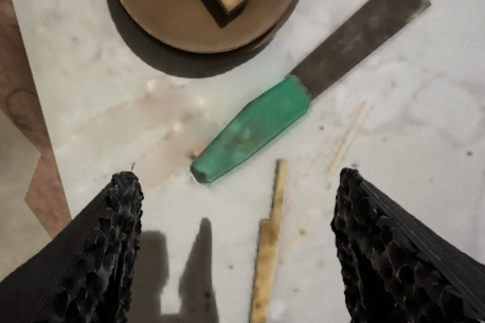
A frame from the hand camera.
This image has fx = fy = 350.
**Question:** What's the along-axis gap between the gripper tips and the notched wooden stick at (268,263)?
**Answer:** 6.7 cm

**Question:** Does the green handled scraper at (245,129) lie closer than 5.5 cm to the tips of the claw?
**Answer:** no

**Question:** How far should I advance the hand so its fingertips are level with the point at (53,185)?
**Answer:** 21.5 cm

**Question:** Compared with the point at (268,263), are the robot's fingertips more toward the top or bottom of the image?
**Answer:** top

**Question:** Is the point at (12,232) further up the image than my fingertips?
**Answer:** no

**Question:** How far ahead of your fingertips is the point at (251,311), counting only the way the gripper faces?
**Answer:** 4.7 cm

